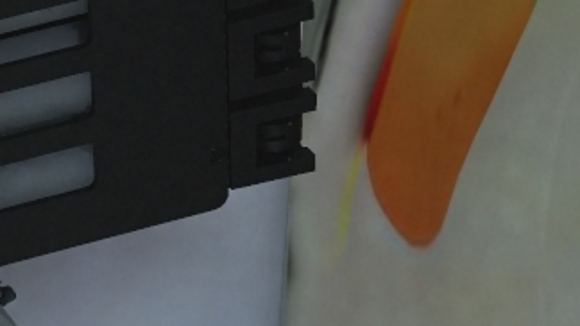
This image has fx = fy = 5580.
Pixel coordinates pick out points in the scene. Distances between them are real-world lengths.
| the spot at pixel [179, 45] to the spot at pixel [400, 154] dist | 0.12 metres |
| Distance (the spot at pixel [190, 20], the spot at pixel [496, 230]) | 0.12 metres |
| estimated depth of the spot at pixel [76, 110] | 1.75 metres |
